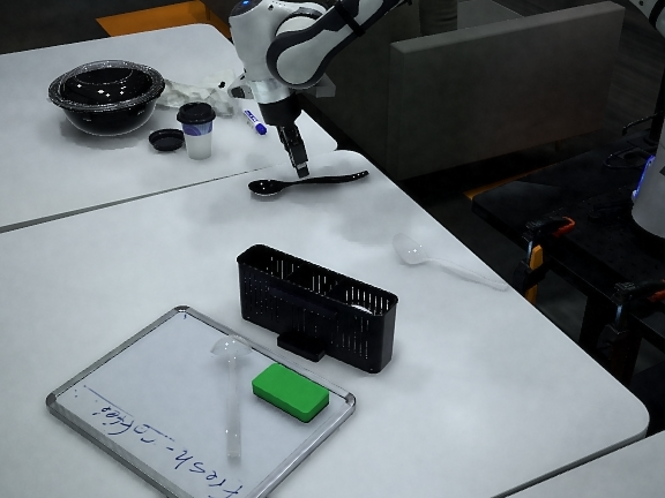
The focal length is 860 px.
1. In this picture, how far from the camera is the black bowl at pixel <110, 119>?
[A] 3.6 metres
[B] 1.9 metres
B
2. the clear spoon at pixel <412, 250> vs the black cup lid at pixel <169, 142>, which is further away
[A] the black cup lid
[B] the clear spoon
A
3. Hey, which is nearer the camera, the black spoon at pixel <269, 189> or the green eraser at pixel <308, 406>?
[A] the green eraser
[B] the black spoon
A
